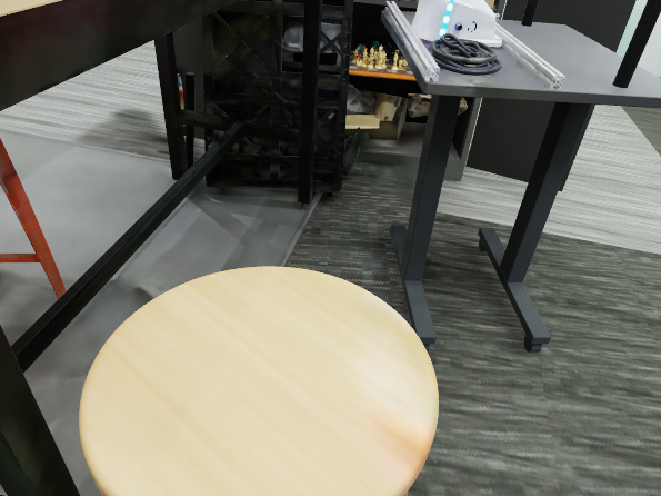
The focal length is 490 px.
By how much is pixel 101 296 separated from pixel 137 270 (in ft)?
0.478

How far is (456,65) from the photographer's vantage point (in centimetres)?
98.8

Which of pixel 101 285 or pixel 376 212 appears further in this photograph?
pixel 376 212

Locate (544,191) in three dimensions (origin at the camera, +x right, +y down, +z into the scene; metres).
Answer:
(0.610, -0.159, 1.370)

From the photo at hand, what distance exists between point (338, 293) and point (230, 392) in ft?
0.593

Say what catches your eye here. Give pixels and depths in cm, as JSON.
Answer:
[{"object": "stool", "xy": [208, 375], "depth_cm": 47.3}]

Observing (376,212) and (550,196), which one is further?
(376,212)

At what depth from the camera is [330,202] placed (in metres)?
2.082

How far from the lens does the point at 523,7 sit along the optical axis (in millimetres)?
1861

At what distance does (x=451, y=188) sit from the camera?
2.286m

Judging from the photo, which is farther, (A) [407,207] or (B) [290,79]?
(A) [407,207]

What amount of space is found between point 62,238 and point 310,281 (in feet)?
4.733

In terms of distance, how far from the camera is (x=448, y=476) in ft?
3.630

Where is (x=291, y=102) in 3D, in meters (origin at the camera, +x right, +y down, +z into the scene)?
(-0.146, -0.554, 1.906)

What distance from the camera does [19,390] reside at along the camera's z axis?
0.542 metres

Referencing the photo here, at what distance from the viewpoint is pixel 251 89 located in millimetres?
1935

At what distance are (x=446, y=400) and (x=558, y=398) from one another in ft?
1.053

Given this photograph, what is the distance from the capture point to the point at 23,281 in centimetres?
153.9
